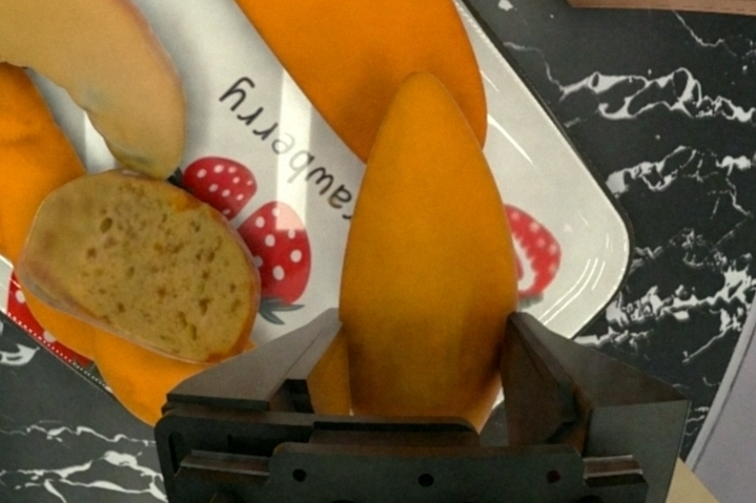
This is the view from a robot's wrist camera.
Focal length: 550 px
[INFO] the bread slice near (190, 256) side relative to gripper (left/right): left
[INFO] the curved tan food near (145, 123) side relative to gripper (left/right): left
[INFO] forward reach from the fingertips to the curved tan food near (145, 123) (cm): 2.5
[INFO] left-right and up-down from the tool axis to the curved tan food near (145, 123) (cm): 10.9 to the left, then 8.0 up
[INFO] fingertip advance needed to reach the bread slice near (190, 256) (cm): 4.5
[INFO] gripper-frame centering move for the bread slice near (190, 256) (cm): 10.0 to the left, then 2.5 up
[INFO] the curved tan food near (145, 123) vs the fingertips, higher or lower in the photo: higher
